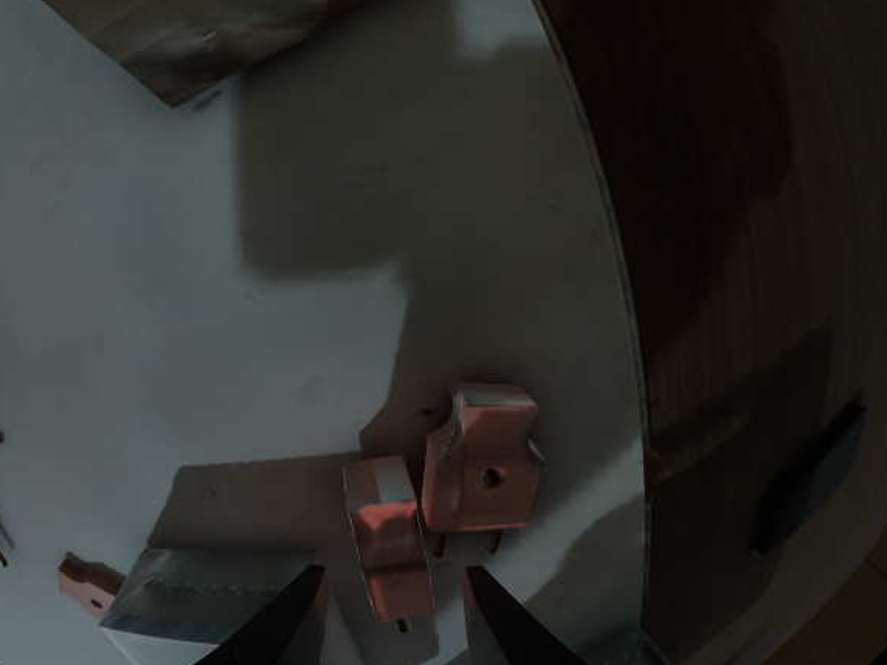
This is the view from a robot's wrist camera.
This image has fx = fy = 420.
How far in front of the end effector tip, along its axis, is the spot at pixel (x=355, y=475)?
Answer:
Along the tool axis, the spot at pixel (x=355, y=475) sits beyond the tool tip by 1.8 centimeters.
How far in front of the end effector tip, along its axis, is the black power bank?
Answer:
Along the tool axis, the black power bank sits beyond the tool tip by 7.0 centimeters.
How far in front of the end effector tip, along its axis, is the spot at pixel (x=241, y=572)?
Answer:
Along the tool axis, the spot at pixel (x=241, y=572) sits beyond the tool tip by 1.8 centimeters.
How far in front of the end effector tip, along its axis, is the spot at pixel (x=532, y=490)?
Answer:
Along the tool axis, the spot at pixel (x=532, y=490) sits beyond the tool tip by 2.1 centimeters.
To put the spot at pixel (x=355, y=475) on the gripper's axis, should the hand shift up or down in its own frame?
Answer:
To aim directly at the spot at pixel (x=355, y=475), the end effector must shift, in its own frame, up.
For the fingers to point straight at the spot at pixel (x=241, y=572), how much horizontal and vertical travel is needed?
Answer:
Before approaching the spot at pixel (x=241, y=572), the arm must first move 5.0 centimeters left and 2.0 centimeters down.
